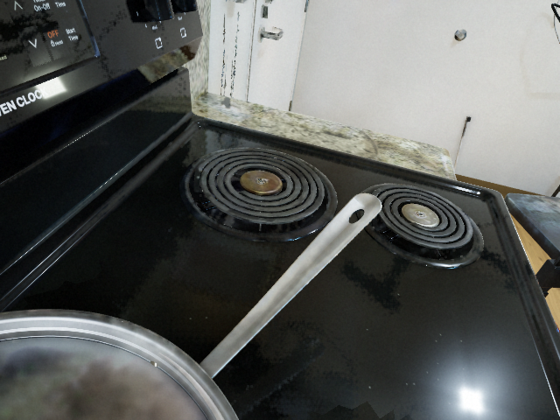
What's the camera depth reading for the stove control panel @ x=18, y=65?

31.4 cm

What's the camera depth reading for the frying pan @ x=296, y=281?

31.2 cm

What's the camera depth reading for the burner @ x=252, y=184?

54.3 cm

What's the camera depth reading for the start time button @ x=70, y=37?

36.3 cm

